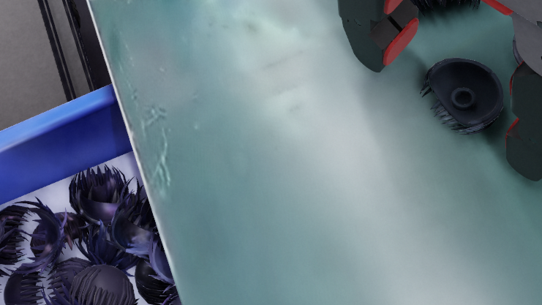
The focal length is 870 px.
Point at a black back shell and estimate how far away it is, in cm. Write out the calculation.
Pixel: (474, 83)
Edge pixels: (425, 76), (499, 112)
Apparent size = sqrt((499 - 425)^2 + (112 - 76)^2) = 82 px
Physical size ≈ 5.6 cm
Depth = focal length * physical size / apparent size = 870 * 5.6 / 82 = 59.4 cm
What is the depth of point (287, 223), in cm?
60.1
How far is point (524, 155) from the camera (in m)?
0.538
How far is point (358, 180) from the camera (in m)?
0.603
